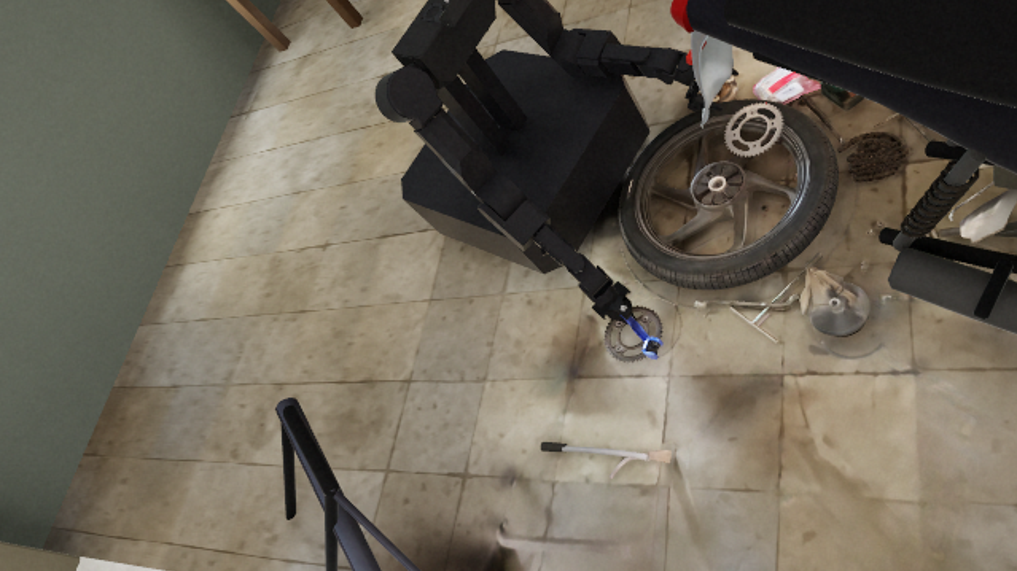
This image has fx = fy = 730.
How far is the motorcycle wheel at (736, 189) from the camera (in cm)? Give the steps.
Physical size ≈ 59.1 cm
Endpoints: (625, 246), (830, 143)
Apparent size = √((830 − 625)² + (246 − 143)²) = 229 px
Depth = focal length × physical size ÷ apparent size = 730 × 59.1 ÷ 229 = 188.4 cm
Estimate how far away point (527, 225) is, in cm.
188.5
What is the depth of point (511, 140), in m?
2.190
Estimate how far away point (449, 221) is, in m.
2.233
